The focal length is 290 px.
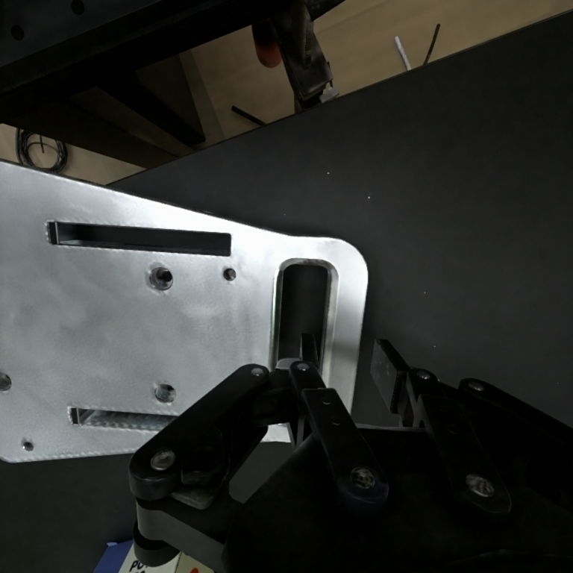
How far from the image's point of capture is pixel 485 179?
16.3cm

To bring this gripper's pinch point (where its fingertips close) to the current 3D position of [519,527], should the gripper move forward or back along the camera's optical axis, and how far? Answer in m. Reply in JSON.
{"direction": "back", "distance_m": 0.105}

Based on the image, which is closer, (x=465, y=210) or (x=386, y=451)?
(x=386, y=451)

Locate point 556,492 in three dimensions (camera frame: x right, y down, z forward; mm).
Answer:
(83, 64, 91)

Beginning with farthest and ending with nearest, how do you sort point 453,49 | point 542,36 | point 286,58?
point 453,49 > point 286,58 > point 542,36

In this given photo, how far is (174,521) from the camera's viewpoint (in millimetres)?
68

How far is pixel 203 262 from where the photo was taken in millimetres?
158

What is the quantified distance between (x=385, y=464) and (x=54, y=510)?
0.928ft

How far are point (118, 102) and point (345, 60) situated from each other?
0.685 m

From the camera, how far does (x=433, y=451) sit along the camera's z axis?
0.265ft

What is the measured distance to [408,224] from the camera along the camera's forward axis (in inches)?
6.70

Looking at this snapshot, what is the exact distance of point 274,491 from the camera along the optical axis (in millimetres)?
68

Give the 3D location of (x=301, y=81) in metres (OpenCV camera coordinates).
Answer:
(0.010, -0.131, 0.189)

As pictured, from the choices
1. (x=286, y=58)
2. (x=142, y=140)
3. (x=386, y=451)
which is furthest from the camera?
(x=142, y=140)

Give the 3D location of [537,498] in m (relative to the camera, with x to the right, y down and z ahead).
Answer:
(0.059, 0.050, 0.070)

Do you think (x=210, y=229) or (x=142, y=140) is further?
(x=142, y=140)

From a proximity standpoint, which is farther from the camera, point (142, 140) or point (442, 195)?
point (142, 140)

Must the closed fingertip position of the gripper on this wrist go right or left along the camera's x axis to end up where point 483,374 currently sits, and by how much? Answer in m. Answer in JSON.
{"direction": "right", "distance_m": 0.096}

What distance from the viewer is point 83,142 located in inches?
14.72

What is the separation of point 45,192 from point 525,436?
22.9cm

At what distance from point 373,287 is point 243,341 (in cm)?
8.4

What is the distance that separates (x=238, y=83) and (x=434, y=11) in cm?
55.1

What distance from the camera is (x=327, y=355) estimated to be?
16.8 cm

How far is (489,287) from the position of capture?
177 mm

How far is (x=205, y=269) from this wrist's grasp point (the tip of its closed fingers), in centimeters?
8.8

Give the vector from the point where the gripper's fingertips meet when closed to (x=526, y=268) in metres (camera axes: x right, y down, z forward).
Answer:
(0.110, -0.048, 0.007)

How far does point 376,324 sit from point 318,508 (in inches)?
5.21
